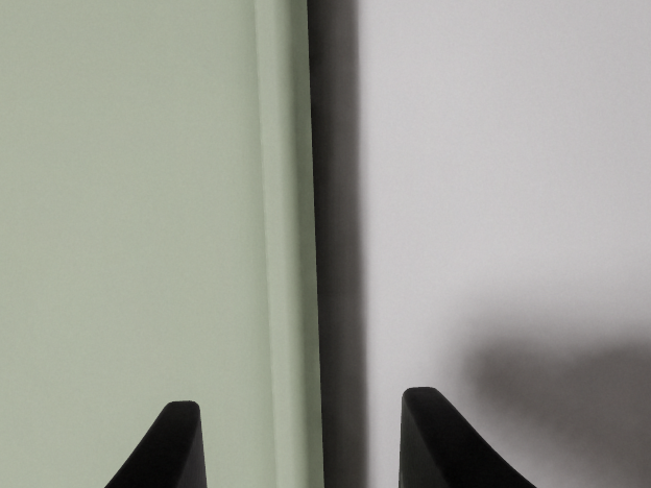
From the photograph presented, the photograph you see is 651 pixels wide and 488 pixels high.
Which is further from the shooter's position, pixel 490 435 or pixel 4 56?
pixel 4 56

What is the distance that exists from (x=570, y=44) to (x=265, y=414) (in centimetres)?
9.3

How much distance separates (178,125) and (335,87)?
0.119ft

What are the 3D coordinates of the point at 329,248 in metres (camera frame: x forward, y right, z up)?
(0.162, 0.001, -0.001)

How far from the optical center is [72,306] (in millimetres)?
190

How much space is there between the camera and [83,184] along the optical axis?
184mm

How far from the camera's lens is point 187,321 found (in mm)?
176

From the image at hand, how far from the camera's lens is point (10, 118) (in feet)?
0.629

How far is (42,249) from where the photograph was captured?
0.193 meters

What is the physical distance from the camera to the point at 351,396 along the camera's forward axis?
163 mm

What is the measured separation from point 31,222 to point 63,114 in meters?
0.029

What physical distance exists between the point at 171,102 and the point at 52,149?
0.120 feet

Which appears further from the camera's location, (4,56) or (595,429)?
(4,56)

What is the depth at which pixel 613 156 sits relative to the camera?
0.452ft

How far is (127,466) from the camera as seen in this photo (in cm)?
8.7

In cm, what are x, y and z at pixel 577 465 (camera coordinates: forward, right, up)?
(14.5, 4.5, -4.0)

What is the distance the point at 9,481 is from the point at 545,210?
0.157 meters

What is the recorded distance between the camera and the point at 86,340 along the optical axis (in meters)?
0.190

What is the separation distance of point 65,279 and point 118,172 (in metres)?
0.032

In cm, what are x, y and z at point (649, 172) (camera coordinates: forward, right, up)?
(13.6, 5.2, 1.1)
